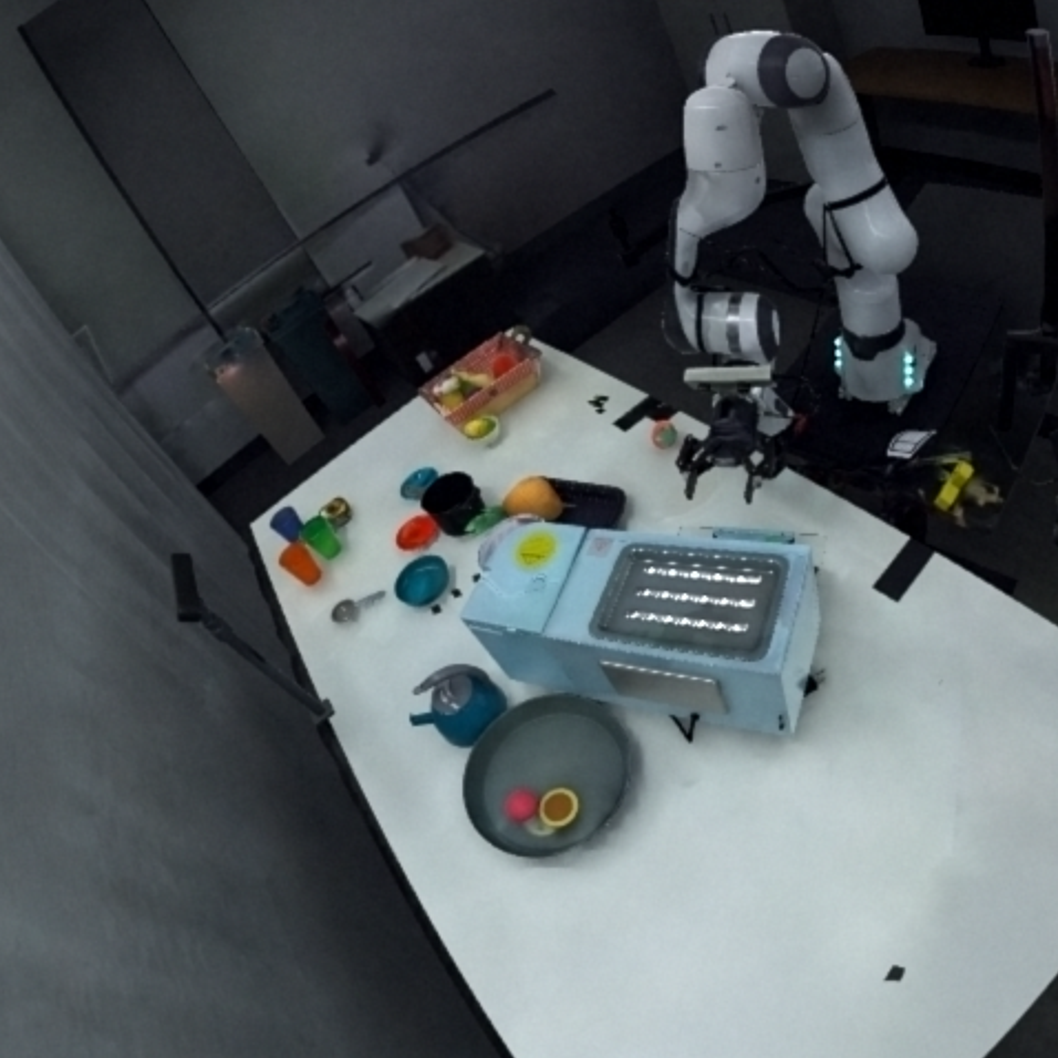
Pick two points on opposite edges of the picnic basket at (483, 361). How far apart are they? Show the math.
Physical size: about 28.3 cm
Opposite edges: (440, 414), (537, 347)
Size in the image = sqrt((537 - 440)^2 + (414 - 347)^2) = 118 px
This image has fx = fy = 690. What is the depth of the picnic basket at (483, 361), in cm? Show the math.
Depth = focal length * physical size / size in the image = 690 * 28.3 / 118 = 165.5 cm
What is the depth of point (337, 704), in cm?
118.1
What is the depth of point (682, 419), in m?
1.35
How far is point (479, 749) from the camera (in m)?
0.98
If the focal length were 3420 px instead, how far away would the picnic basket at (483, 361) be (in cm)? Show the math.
Depth = focal length * physical size / size in the image = 3420 * 28.3 / 118 = 820.2 cm
